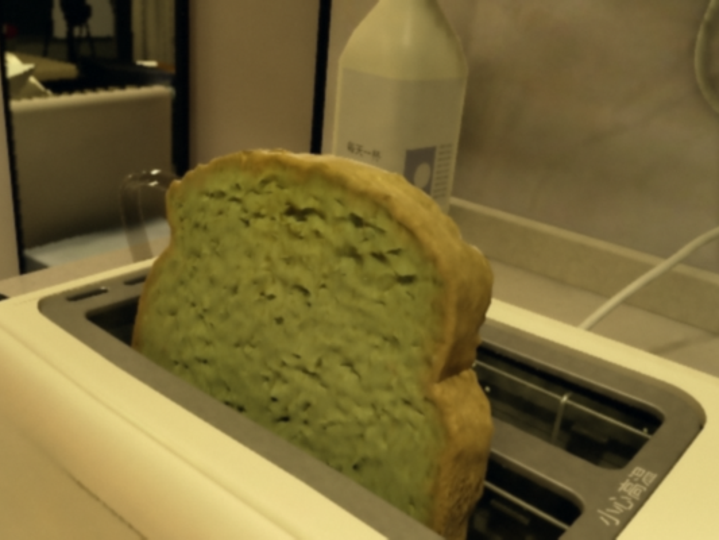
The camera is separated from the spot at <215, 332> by 18.0 centimetres.
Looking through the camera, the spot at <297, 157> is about 16.4 centimetres away.
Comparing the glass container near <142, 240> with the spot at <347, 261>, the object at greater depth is the glass container near <142, 240>.
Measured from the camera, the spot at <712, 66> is 57.6 centimetres away.
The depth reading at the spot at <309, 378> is 16.3 centimetres.
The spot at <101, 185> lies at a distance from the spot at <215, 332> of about 107.8 centimetres.
